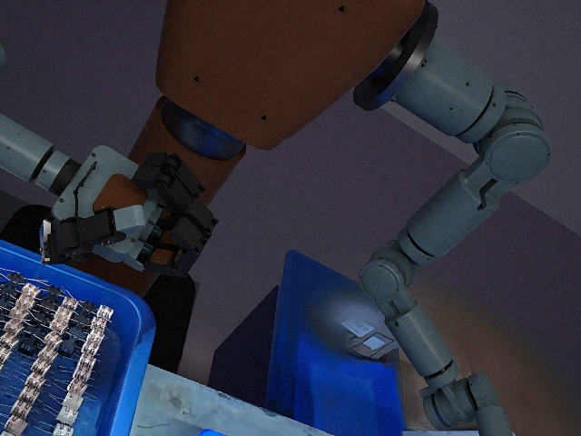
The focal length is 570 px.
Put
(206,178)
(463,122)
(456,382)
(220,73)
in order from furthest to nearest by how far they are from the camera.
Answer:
1. (456,382)
2. (206,178)
3. (463,122)
4. (220,73)

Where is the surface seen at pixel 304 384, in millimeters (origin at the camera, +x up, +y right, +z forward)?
(-391, 33, 1332)

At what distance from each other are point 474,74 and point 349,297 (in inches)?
33.82

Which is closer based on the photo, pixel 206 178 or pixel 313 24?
pixel 313 24

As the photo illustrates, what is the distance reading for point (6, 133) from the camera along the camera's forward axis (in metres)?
0.569

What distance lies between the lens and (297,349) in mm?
1393

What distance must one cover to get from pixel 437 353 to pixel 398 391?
48.7cm

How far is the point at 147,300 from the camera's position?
1.348 m

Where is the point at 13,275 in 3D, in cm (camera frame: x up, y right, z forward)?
(-6.7, -32.0, 65.5)

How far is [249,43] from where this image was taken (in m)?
0.693

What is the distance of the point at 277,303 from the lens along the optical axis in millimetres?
1449

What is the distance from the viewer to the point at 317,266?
1482 millimetres

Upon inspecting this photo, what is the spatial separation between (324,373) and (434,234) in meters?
0.639

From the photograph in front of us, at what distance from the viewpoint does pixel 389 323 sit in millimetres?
914

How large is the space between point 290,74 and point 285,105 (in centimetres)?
4.5

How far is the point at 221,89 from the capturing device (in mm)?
738

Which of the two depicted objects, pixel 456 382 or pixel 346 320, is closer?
pixel 456 382

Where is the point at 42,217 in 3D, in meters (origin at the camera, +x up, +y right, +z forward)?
(0.001, -0.584, 1.333)

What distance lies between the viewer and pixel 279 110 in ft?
2.471

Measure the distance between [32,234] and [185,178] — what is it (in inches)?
32.93

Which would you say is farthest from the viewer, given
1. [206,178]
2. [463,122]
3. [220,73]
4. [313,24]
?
[206,178]

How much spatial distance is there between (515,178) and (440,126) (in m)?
0.133

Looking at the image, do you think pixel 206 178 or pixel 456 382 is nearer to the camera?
pixel 206 178
